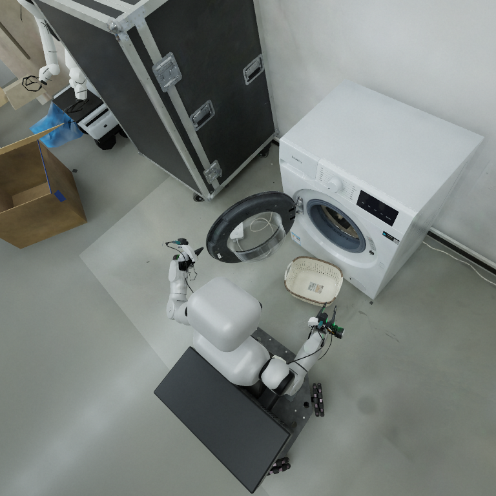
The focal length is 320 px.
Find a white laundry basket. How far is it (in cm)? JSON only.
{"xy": [315, 290], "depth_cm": 187.0}
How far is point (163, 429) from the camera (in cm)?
170.1
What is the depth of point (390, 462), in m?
1.460
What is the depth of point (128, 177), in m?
2.572
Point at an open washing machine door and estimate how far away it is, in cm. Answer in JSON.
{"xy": [260, 221], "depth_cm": 144.4}
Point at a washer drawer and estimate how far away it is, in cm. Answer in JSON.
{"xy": [307, 162], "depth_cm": 126.5}
